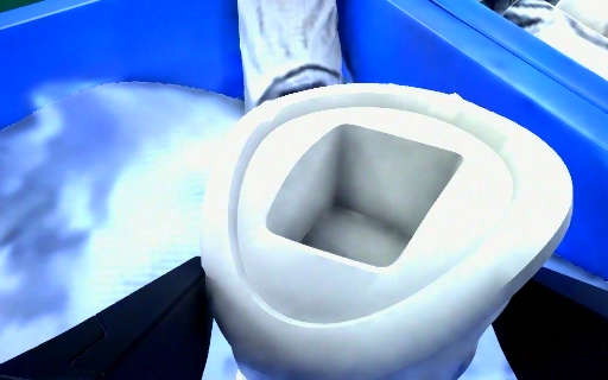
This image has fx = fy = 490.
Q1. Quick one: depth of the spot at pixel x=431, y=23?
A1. about 23.6 centimeters

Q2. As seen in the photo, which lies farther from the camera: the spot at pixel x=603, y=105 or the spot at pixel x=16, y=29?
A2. the spot at pixel x=16, y=29

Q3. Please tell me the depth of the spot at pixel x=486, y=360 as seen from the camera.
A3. about 22.0 centimeters

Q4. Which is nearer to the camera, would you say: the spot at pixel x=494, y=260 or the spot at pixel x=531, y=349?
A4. the spot at pixel x=494, y=260

